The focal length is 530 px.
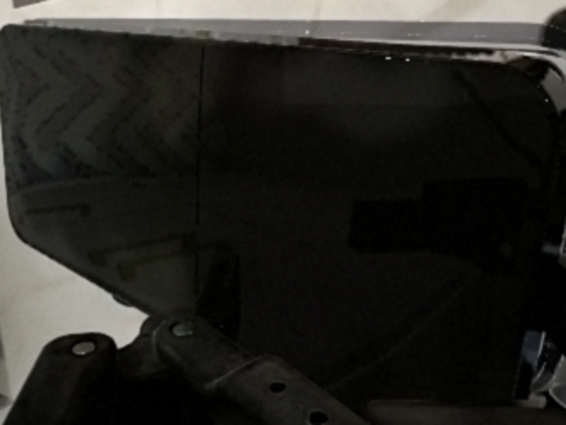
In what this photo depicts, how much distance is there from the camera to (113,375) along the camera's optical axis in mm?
104

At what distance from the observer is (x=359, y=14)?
0.440 metres

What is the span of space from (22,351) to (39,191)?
2.372 ft

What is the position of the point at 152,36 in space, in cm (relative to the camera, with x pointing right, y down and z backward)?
(-5.2, -7.1, -20.9)

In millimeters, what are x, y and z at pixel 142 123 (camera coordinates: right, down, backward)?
(-59, -38, -222)

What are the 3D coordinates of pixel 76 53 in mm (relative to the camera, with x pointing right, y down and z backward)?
(-96, -74, -243)

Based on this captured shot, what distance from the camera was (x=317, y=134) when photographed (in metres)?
0.167

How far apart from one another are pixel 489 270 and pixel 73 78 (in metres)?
0.203

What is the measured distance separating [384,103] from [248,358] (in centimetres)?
8.4

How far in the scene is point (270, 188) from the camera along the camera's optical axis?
0.606 ft

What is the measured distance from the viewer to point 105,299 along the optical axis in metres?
0.741

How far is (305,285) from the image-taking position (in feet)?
0.605

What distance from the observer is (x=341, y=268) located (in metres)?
0.173

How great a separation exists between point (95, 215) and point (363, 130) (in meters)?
0.157

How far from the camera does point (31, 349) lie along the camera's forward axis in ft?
2.912

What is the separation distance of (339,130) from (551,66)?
68 mm

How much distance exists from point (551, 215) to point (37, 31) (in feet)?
0.809

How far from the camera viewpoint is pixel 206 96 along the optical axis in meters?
0.195
